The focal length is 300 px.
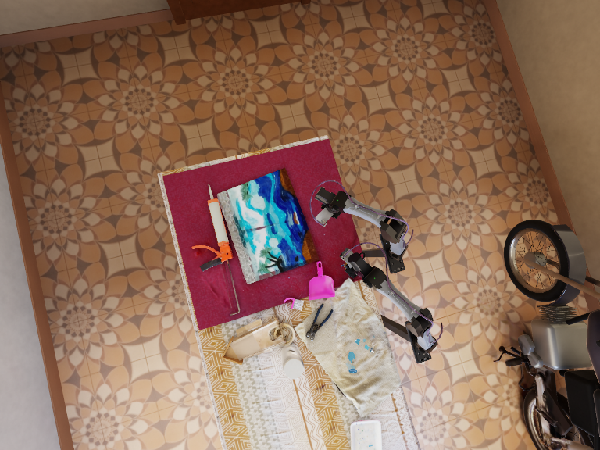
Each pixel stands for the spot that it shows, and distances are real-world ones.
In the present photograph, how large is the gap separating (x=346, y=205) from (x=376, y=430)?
111.0 centimetres

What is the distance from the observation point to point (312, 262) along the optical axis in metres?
1.510

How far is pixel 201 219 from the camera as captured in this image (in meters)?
1.475

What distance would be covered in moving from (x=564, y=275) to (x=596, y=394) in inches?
26.26

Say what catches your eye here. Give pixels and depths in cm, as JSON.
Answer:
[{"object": "mosaic panel", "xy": [287, 237], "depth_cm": 150.2}, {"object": "pink dustpan", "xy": [319, 288], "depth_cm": 149.6}, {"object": "beige towel", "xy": [379, 364], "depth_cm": 148.6}, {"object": "light brown container", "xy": [248, 338], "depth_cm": 138.1}]

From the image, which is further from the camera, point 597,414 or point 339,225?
point 597,414

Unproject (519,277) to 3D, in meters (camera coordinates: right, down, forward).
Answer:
(1.702, 0.409, 2.334)

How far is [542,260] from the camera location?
6.980ft

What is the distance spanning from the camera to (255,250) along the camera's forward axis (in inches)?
58.21

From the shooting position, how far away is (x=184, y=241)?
1.456 meters

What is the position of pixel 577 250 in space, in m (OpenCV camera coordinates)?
(1.729, 0.158, 1.871)

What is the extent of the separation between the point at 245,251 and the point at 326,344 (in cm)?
60.5

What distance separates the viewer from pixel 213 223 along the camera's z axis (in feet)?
4.730

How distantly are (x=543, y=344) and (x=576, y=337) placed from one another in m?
0.188

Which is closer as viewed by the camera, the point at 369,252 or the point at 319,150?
the point at 319,150

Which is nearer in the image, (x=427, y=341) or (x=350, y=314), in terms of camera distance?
(x=427, y=341)

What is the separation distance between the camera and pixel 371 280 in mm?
1218

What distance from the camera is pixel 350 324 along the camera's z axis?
1494mm
